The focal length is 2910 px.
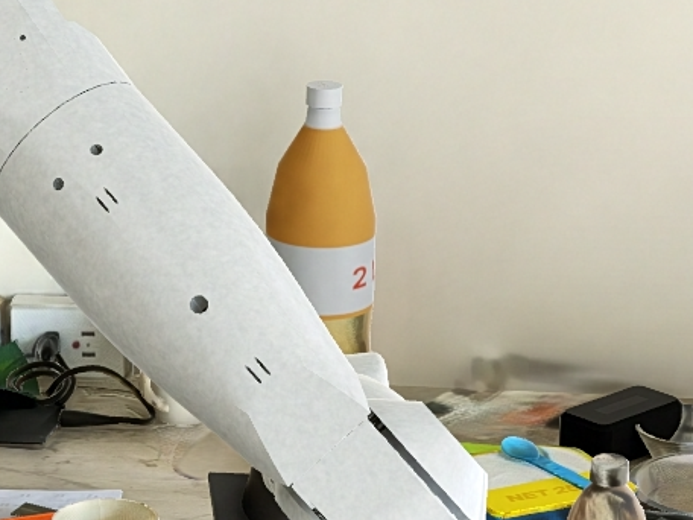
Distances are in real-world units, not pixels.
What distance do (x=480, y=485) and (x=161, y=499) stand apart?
99.2cm

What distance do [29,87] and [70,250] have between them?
0.334 feet

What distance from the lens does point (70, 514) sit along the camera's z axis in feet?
7.604

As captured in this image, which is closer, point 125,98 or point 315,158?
point 125,98

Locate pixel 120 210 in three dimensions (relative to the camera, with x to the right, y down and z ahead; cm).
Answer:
(-13.1, -2.9, 168.7)

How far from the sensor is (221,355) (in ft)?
5.453

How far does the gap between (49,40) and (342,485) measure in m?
0.322

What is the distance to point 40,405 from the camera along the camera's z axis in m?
2.837

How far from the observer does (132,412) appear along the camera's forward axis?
2867 mm

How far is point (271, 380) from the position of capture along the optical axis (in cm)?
166.0

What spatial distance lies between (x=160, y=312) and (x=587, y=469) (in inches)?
39.72

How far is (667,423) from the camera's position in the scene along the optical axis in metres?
2.762

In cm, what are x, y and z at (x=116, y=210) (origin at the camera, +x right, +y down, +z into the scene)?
(-13.4, -2.9, 168.7)

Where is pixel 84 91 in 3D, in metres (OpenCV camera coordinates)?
(-0.155, -0.100, 1.724)

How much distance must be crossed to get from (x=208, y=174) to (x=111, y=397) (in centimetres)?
120.8

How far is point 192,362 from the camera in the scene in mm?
1669

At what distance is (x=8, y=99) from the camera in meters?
1.719

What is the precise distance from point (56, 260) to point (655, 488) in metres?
1.074

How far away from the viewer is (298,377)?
1660 millimetres
